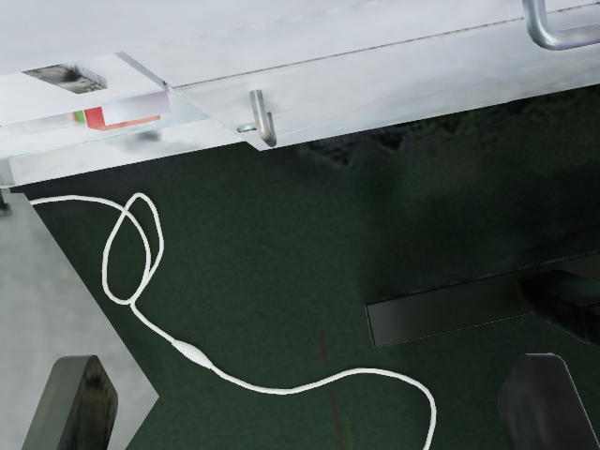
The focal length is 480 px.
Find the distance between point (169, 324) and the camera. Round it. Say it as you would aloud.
Ninety-four centimetres

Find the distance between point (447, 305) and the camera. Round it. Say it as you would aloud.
Eighty-four centimetres

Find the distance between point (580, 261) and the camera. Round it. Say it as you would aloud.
Eighty-four centimetres

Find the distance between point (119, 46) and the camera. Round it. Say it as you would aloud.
Ten centimetres

